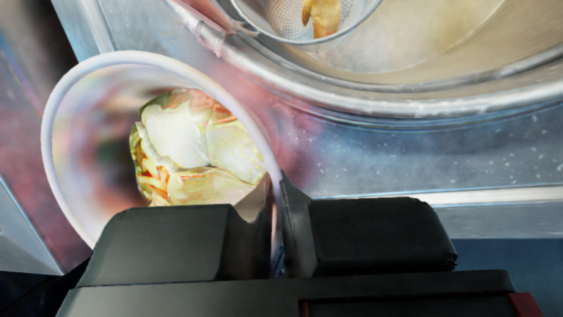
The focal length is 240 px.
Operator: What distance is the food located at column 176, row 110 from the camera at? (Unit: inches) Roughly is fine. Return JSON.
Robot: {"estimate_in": 6}
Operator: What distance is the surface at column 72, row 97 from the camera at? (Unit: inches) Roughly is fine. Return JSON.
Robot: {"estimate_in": 6}
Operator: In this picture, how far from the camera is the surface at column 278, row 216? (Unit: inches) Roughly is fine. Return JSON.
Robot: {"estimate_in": 5}
